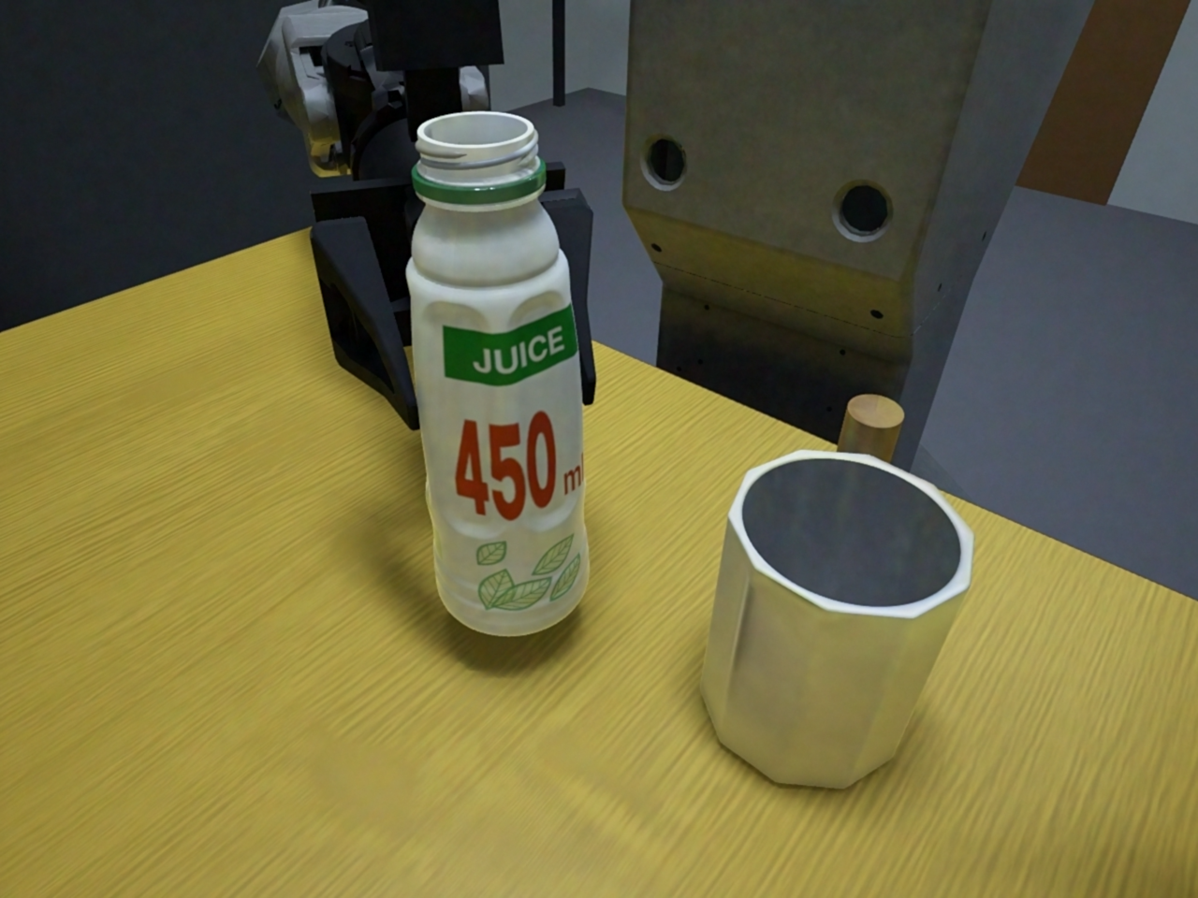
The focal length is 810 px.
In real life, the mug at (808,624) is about 14 cm long.
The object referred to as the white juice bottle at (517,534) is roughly 20 cm long.
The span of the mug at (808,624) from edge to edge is 8 cm.
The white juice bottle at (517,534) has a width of 6 cm.
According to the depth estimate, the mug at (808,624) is 26 cm from the camera.
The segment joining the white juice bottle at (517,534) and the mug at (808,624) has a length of 11 cm.
